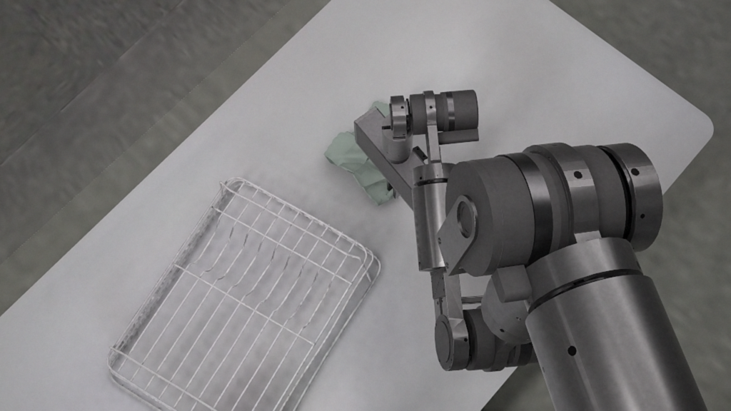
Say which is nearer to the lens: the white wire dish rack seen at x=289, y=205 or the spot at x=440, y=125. the spot at x=440, y=125
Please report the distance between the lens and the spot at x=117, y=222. about 1.53 meters
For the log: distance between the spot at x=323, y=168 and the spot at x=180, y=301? about 0.34 meters
